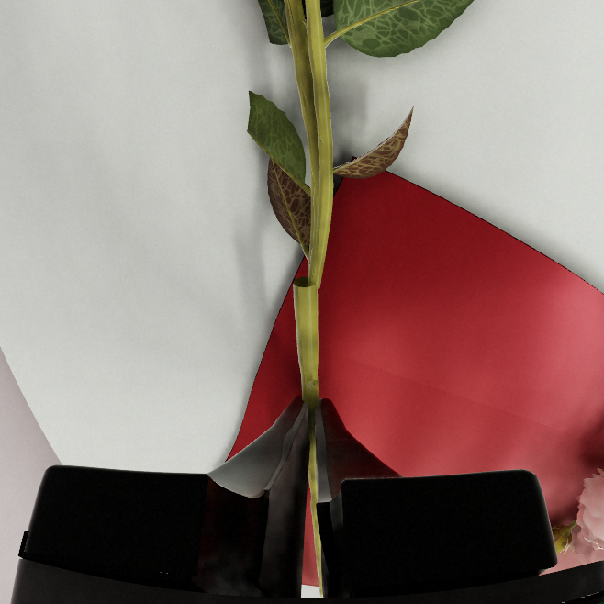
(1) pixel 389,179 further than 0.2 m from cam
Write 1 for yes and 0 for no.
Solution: 0
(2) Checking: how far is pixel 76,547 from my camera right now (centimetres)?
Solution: The camera is 2.9 cm from pixel 76,547.
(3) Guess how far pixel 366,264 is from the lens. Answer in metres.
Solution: Roughly 0.127 m from the viewpoint.
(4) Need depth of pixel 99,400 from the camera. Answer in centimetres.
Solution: The depth is 16.8 cm.
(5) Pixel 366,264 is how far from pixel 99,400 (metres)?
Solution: It comes to 0.133 m.
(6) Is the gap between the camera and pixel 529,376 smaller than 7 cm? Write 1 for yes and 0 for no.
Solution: 0
